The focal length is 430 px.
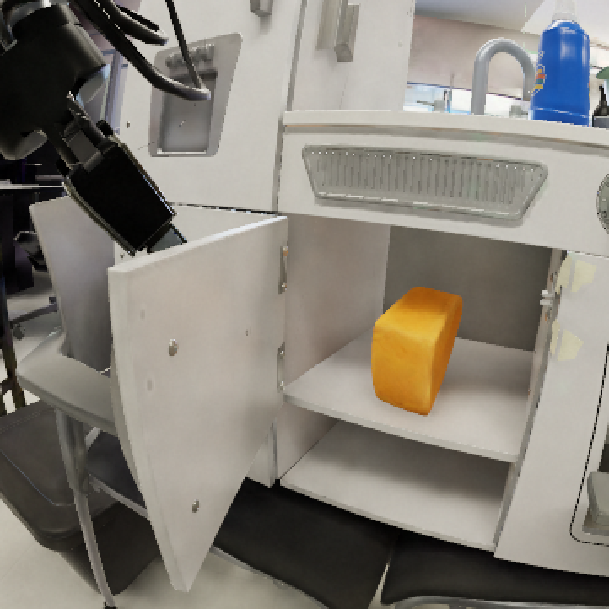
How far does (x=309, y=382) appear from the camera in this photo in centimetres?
45.0

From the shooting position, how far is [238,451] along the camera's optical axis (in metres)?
0.29

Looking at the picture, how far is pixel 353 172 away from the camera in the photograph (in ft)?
1.06

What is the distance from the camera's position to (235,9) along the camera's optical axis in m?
0.35

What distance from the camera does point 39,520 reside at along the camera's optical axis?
585 mm

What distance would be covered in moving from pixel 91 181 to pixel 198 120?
0.925ft

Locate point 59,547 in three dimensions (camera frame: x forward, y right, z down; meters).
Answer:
(0.562, -0.426, 0.396)

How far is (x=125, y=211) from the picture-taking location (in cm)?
18.4

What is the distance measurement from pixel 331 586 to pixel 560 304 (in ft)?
1.15

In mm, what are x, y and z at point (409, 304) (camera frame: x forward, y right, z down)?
(387, 96, 0)

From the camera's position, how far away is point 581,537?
0.28 metres

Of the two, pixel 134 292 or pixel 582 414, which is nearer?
pixel 134 292

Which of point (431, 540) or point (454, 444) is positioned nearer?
point (454, 444)

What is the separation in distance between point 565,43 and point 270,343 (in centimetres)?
34.1

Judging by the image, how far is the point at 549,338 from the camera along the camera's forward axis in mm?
277

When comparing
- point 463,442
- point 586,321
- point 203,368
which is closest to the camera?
point 203,368

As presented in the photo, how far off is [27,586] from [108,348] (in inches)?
26.52

